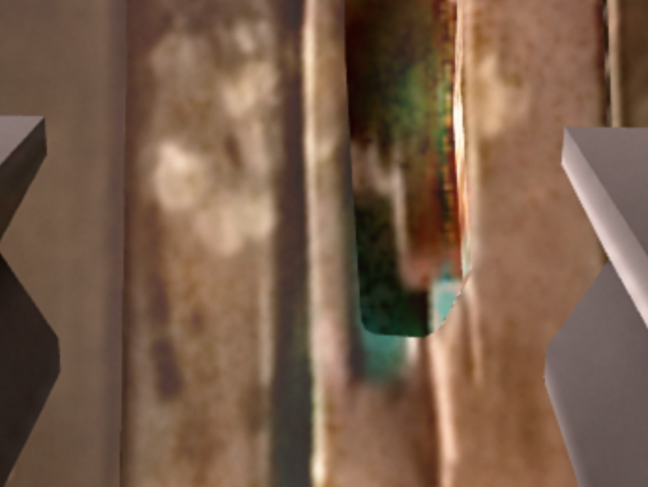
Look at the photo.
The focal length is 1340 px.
**Question:** Distance of the point at [566, 334] from the lens?
**Answer:** About 4.2 in

**Question:** Let me know whether the point at [416, 427] is farther from the camera than 10 in.
**Answer:** No

**Question:** In the actual world, the point at [530, 394] is how far from the point at [457, 431]?
**Answer:** About 0.5 in

**Question:** Compute the depth of the point at [583, 70] in camera coordinates.
**Answer:** About 8.3 in

